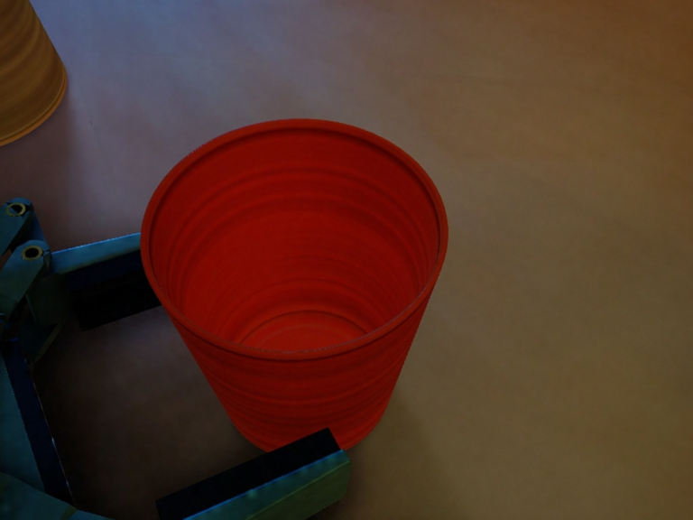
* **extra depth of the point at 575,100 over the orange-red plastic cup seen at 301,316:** 0.071 m
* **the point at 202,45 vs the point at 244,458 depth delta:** 0.122 m
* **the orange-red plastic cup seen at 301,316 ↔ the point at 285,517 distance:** 0.083 m
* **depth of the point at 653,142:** 0.345 m
